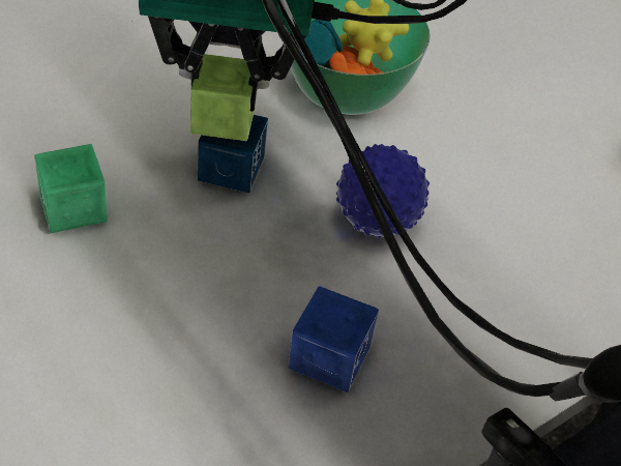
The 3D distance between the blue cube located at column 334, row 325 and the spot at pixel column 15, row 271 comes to 29.4cm.
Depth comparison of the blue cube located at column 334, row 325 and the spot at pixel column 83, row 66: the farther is the spot at pixel column 83, row 66.
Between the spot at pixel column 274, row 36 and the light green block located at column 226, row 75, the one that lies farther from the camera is the spot at pixel column 274, row 36.
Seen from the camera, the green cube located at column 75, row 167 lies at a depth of 93.1cm.
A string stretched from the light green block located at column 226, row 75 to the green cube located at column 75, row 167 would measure 16.1cm.
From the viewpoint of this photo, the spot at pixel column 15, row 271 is 91.1cm away.
